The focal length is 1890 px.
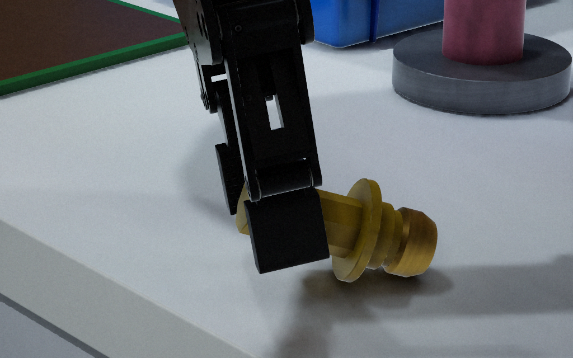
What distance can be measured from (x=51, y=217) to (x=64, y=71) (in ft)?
0.412

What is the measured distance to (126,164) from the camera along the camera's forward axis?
0.585m

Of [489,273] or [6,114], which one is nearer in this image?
[489,273]

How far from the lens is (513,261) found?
0.521m

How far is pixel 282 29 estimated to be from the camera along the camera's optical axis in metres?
0.433

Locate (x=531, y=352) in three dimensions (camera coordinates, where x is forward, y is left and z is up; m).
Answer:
(0.469, -0.061, -0.043)

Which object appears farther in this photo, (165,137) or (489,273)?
(165,137)

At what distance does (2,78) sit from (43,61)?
22 millimetres

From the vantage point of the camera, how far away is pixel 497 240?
535 millimetres

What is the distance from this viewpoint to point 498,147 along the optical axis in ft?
1.983

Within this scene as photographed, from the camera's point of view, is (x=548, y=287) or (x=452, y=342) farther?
(x=548, y=287)

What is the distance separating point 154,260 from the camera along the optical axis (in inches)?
20.35

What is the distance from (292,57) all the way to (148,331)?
0.099 metres

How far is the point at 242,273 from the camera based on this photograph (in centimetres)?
51.0

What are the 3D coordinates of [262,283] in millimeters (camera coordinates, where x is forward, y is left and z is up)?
(504, 6, -28)

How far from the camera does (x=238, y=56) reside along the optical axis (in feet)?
1.423

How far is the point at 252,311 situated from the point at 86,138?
5.45 inches
